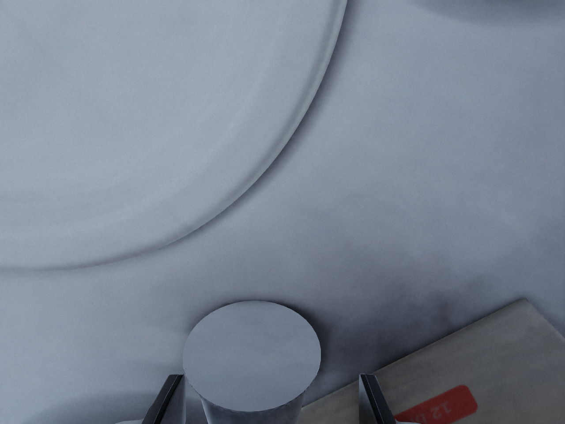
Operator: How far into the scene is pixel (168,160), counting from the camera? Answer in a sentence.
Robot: I'd say 148 mm.
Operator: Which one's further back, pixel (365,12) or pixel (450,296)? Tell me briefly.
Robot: Farther: pixel (450,296)
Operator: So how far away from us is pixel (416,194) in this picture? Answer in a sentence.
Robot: Its depth is about 164 mm.
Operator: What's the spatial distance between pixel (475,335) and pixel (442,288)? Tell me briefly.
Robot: Close to 25 mm.
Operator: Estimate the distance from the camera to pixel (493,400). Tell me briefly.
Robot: 155 mm or so.
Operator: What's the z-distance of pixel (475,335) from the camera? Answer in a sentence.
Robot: That's 181 mm.
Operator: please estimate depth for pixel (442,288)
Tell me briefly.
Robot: About 181 mm from the camera.
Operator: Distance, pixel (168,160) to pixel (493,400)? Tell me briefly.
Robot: Around 145 mm, point to point.
